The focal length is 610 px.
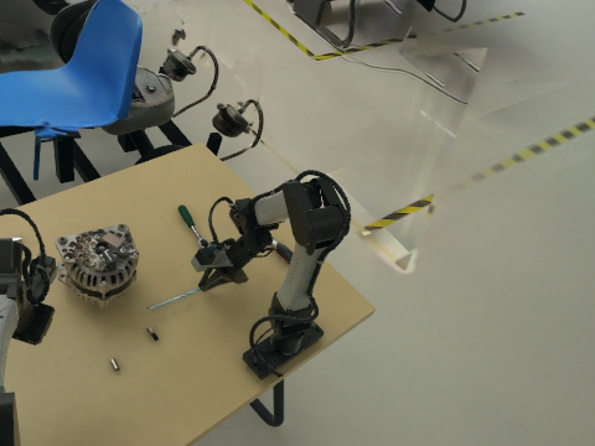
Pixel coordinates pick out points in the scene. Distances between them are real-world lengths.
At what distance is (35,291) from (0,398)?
1.196 ft

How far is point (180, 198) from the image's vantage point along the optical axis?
166.7 centimetres

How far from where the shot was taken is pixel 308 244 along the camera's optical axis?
112.1cm

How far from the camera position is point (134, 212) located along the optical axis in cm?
159.5

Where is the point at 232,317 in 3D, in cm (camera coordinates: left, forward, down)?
(15.3, 143.6, 22.2)

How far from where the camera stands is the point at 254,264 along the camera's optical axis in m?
1.565

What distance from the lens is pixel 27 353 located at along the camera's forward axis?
1.261 m

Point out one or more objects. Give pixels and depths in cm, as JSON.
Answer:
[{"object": "silver alternator", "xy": [87, 270], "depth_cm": 127.9}]

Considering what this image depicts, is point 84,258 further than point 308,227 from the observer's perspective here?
Yes

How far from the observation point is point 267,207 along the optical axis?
1279 millimetres

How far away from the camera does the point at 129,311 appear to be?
1.385 m

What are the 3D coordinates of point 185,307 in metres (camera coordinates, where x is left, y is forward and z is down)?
(0.260, 1.425, 0.197)

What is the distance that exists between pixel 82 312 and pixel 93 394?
0.202 meters

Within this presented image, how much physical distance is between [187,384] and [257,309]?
259 millimetres

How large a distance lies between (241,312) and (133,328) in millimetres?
248

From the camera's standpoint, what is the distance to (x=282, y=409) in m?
1.990

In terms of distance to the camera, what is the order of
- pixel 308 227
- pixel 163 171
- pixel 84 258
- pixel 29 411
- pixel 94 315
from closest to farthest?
pixel 308 227 → pixel 29 411 → pixel 84 258 → pixel 94 315 → pixel 163 171

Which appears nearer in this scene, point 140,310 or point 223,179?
point 140,310
